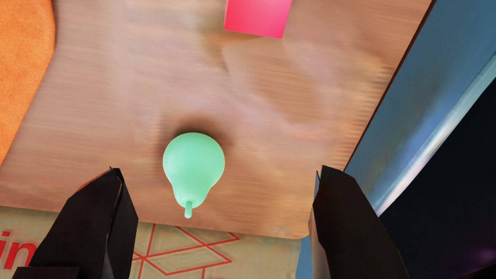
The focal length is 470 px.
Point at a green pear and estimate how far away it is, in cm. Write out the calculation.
Pixel: (196, 157)
Endpoints: (173, 190), (211, 137)
Apparent size = √((211 - 173)² + (190 - 137)²) = 65 px
Physical size ≈ 4.2 cm
Depth = focal length × physical size / apparent size = 470 × 4.2 / 65 = 30.4 cm
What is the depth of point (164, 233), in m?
0.392
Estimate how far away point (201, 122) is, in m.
0.309
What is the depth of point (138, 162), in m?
0.335
